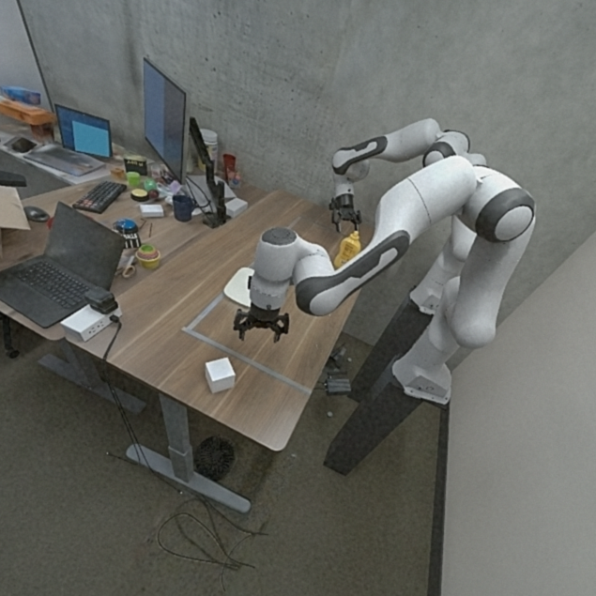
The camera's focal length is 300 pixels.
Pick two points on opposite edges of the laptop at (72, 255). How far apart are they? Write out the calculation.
Physical span ≈ 38.4 cm
Edges: (16, 310), (104, 226)
Span in the image = √((104 − 16)² + (310 − 226)²) = 122 px
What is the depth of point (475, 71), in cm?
126.9
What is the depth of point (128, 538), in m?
1.31
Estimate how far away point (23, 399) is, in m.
1.57
